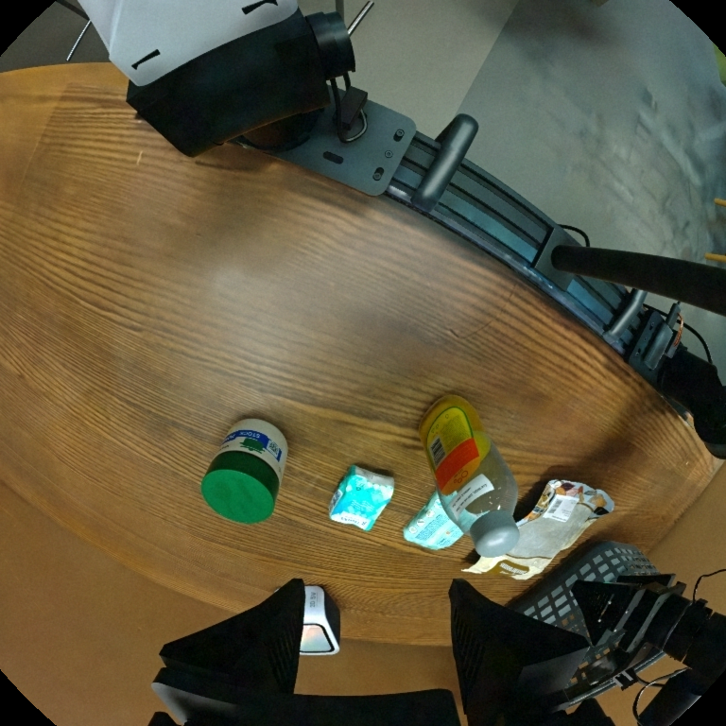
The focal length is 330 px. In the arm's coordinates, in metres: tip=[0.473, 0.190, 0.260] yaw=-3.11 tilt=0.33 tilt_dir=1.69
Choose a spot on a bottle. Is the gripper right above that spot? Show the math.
Bottle: at (472, 453)
Where the gripper would land: (362, 391)
Offset right in the image ≈ 0.079 m
Offset up in the image ≈ -0.006 m
Image right, in the arm's axes = (cos(yaw), sin(yaw)) = (cos(-3.11), sin(-3.11)) = (-1.000, -0.032)
Image up, in the arm's axes = (-sin(yaw), cos(yaw)) = (0.032, -1.000)
Move = offset right × image right + offset up × image up = 0.079 × (-1.000, -0.032) + (-0.006) × (0.032, -1.000) = (-0.079, 0.003) m
Goal = tip + move = (0.473, 0.190) + (-0.079, 0.003) = (0.394, 0.193) m
Distance to move = √((-0.079)² + 0.003²) = 0.079 m
Lined up (within 0.02 m)? 0.079 ≥ 0.02, so no
